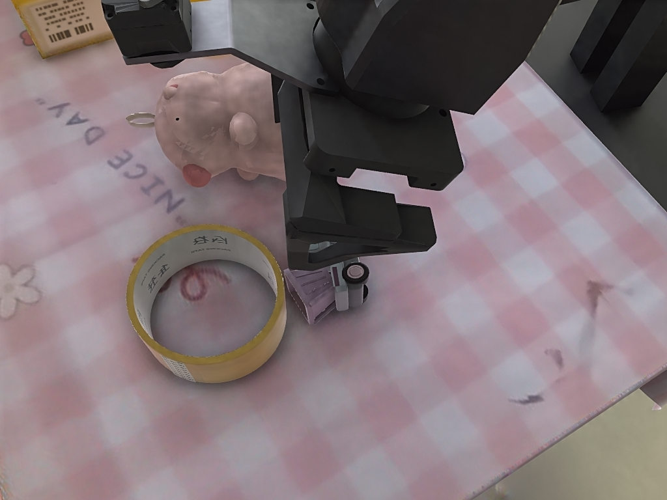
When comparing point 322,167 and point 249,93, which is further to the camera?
point 249,93

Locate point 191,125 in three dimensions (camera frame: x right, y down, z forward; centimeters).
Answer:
(-8.2, -7.1, 34.4)

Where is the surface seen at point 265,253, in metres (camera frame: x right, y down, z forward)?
(-0.039, 0.002, 0.340)

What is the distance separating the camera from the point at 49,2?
415mm

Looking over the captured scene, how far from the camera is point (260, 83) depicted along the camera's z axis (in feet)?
1.14

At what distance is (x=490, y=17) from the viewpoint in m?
0.18

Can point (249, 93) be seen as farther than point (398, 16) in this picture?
Yes

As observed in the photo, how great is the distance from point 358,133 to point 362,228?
0.118 feet

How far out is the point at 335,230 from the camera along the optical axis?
0.23 meters

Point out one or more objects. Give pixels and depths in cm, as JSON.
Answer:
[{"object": "yellow tape roll", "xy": [242, 361], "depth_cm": 32.2}]

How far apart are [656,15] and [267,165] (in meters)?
0.81

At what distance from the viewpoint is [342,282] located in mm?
339

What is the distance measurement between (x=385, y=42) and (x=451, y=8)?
22 mm

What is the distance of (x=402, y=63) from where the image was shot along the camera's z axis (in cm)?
19.7

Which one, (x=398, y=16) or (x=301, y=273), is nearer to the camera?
(x=398, y=16)

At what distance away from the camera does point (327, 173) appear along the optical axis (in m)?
0.23

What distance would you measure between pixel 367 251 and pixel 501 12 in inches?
4.80

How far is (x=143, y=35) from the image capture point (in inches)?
8.10
